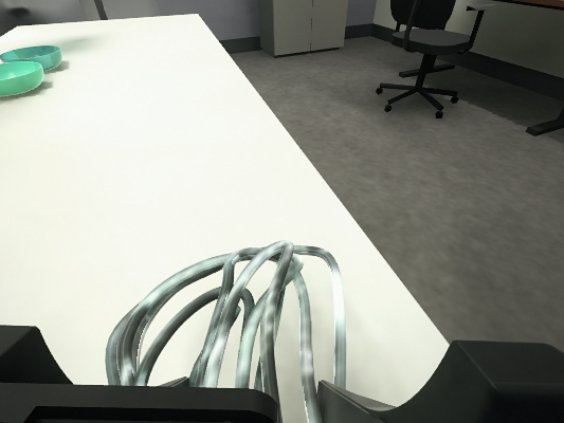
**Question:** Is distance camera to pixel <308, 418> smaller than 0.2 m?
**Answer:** Yes.

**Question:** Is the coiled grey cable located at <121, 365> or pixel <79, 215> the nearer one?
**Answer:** coiled grey cable located at <121, 365>

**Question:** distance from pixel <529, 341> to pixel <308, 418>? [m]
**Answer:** 1.219

